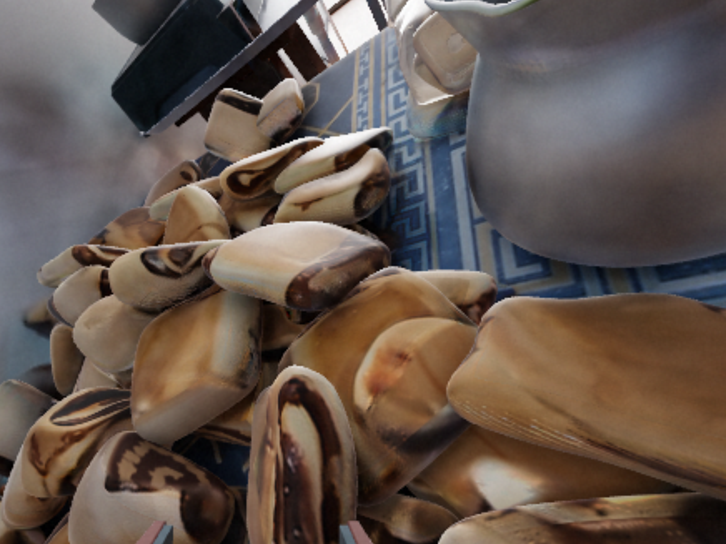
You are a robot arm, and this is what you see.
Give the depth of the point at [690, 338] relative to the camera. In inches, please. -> 7.3
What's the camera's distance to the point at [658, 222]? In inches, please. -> 8.1
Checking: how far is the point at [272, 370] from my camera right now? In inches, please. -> 10.7
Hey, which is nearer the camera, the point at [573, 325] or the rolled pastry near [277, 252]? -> point at [573, 325]
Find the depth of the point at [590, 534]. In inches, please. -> 5.7
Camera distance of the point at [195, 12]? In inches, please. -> 22.8
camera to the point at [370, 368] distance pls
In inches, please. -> 8.2
